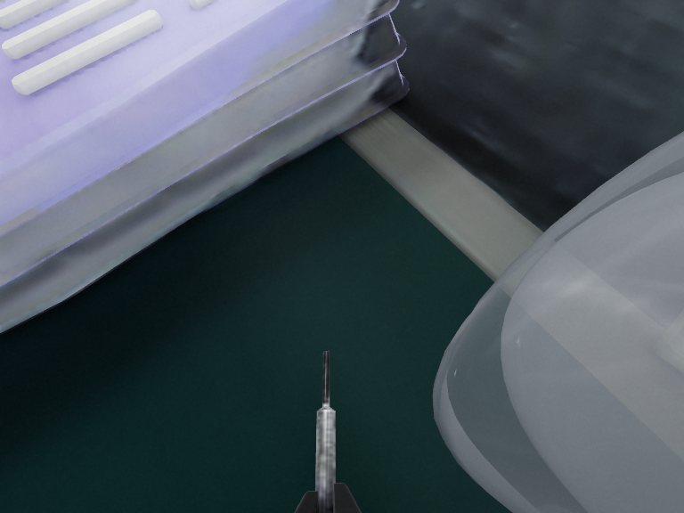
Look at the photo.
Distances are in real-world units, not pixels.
The distance of the spot at (520, 49) from the spot at (203, 137) is about 0.240 meters.
The distance of the spot at (486, 30) from the spot at (634, 94) is about 0.117 meters.
The distance of the spot at (281, 78) from the spot at (143, 132) is about 0.081 meters.
The camera is separated from the spot at (486, 30) by 0.290 meters.
The distance from the camera to the spot at (137, 253) is 0.231 meters.
The spot at (634, 94) appears at a camera distance of 0.242 meters.
